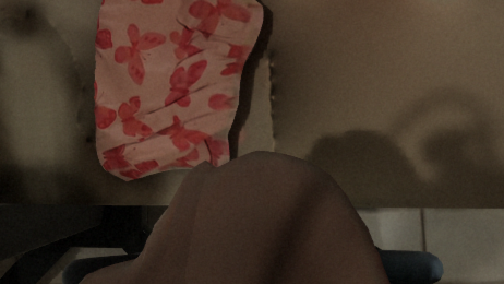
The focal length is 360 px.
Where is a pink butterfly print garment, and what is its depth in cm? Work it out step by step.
Position in the image: (186, 23)
Endpoints: (96, 53), (248, 57)
Size in pixels = sqrt((248 - 96)^2 + (57 - 53)^2) = 152 px
True size ≈ 17.4 cm
Depth = focal length * true size / size in pixels = 360 * 17.4 / 152 = 41.2 cm
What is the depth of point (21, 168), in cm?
43.9
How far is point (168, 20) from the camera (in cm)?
39.2
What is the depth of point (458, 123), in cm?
41.3
